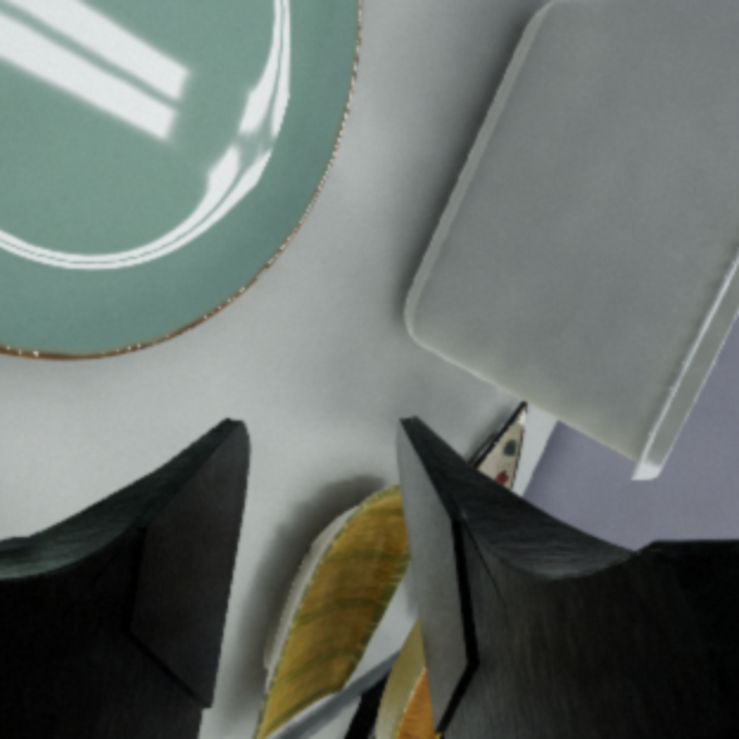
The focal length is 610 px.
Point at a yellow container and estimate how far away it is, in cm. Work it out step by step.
Pixel: (314, 619)
Edges: (265, 738), (392, 485)
Apparent size = sqrt((392 - 265)^2 + (738 - 485)^2) = 283 px
Physical size: about 21.3 cm
Depth = focal length * physical size / apparent size = 610 * 21.3 / 283 = 45.9 cm
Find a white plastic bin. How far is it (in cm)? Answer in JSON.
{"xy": [649, 236], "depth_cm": 31.0}
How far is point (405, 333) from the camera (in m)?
0.422
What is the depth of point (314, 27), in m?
0.229
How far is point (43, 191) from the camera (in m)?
0.180
